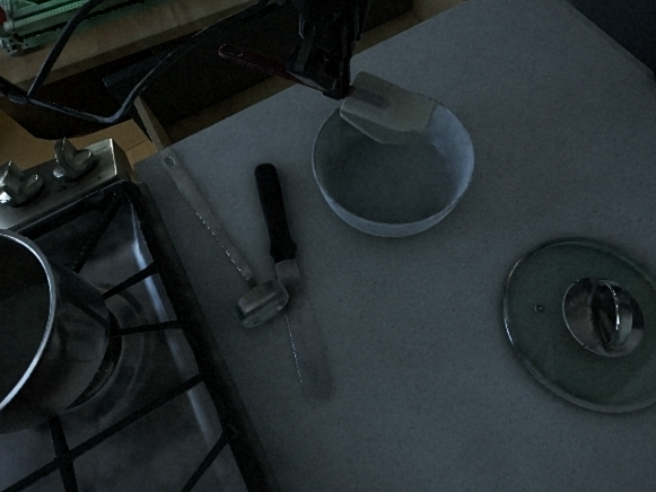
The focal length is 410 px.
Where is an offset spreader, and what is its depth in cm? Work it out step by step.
Location: (305, 345)
Opposite edges: (262, 163), (321, 401)
Span in pixels = √((321 - 262)² + (401 - 163)²) = 245 px
Actual span ≈ 28.1 cm
Depth = focal length × actual span / span in pixels = 410 × 28.1 / 245 = 47.0 cm
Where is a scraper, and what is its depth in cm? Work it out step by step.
Location: (383, 102)
Opposite edges: (342, 93), (425, 129)
Span in pixels = √((425 - 342)² + (129 - 93)²) = 90 px
Actual span ≈ 9.6 cm
Depth = focal length × actual span / span in pixels = 410 × 9.6 / 90 = 43.7 cm
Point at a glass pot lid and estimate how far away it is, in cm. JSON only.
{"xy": [579, 302], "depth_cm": 40.4}
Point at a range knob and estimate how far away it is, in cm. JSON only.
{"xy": [11, 186], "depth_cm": 48.5}
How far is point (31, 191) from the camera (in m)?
0.498
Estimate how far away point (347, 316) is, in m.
0.443
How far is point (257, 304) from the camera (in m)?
0.399
